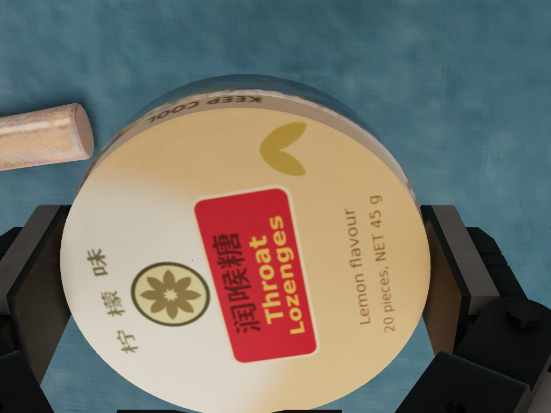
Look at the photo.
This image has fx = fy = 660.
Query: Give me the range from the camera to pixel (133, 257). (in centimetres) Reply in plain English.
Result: The depth is 13.3 cm.
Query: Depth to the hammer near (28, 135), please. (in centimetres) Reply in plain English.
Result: It's about 30.8 cm away.
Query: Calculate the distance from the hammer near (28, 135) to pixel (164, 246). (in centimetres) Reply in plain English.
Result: The distance is about 20.3 cm.
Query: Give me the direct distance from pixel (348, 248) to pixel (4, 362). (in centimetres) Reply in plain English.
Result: Just about 6.8 cm.
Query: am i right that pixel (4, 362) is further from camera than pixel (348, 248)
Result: no
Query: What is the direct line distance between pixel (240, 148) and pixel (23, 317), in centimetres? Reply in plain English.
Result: Just about 4.9 cm.
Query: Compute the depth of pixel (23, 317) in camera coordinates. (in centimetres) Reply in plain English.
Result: 11.7 cm, roughly.
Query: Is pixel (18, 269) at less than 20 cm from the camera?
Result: yes
